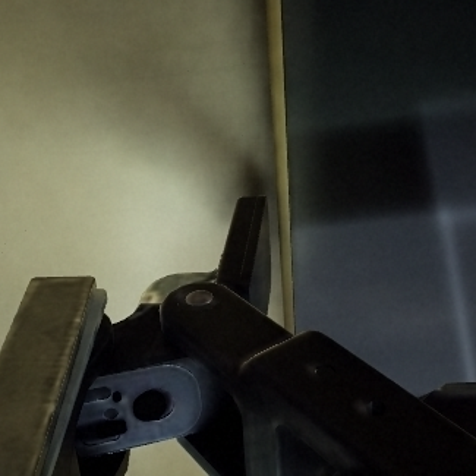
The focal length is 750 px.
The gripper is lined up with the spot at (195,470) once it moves 7.2 cm to the left and 10.1 cm down.
